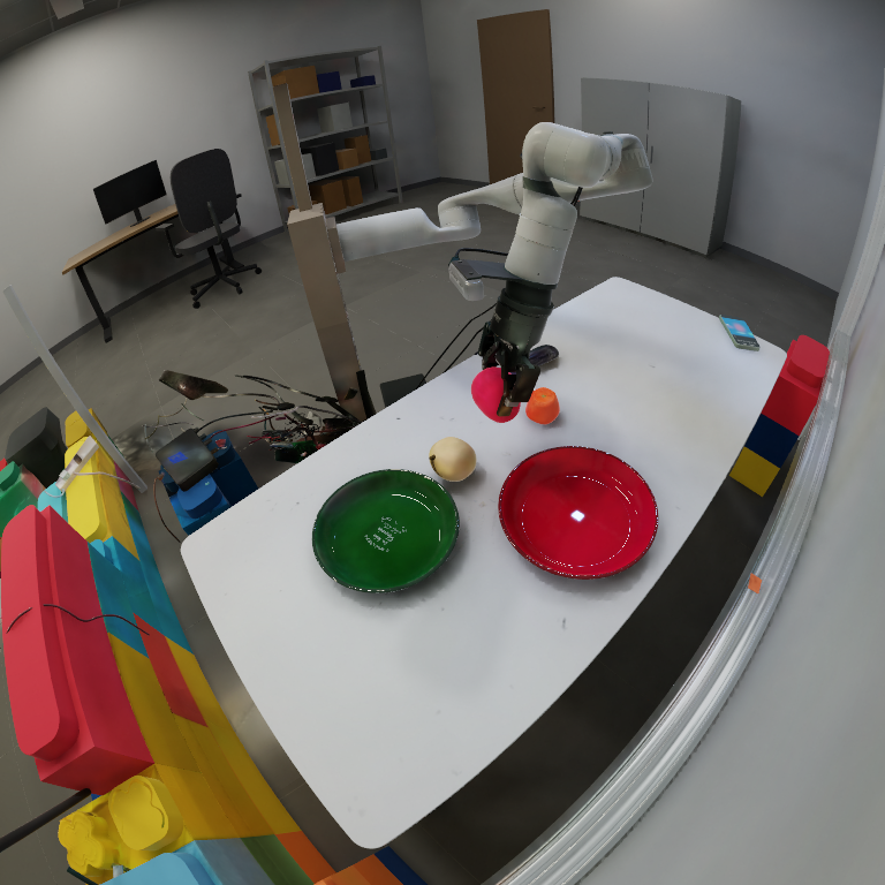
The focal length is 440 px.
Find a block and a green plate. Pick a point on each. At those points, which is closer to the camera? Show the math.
Block: pixel (173, 629), depth: about 102.9 cm
Green plate: pixel (367, 513), depth: about 69.5 cm
Comparison: 69.5 < 102.9
Answer: green plate
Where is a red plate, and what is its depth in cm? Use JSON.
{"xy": [577, 516], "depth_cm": 64.7}
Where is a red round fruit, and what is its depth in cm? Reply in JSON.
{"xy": [493, 387], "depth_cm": 63.8}
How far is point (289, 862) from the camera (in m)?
0.533
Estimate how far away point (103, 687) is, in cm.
49.7
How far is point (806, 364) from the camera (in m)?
0.965
